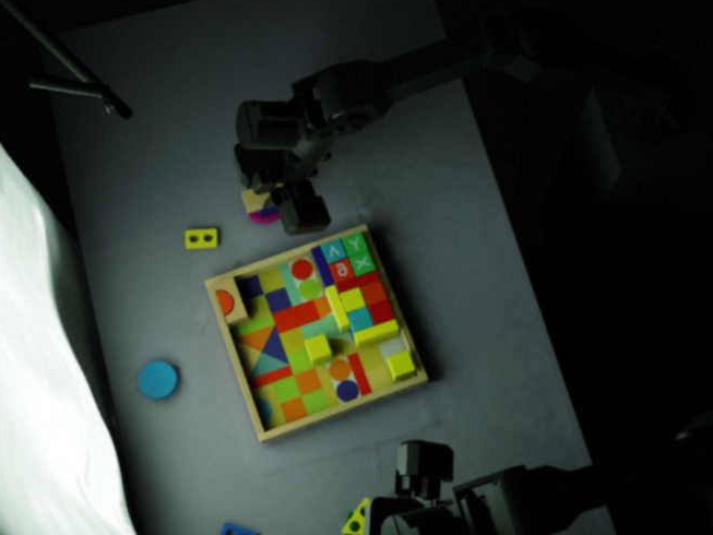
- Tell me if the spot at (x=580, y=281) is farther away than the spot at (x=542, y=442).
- Yes
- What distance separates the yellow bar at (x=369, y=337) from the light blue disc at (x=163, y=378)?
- Close to 0.28 m.
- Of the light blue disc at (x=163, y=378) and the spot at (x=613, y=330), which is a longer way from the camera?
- The spot at (x=613, y=330), by depth.
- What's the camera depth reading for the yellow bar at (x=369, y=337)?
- Approximately 1.47 m.
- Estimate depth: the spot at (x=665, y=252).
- Maybe 2.09 m.
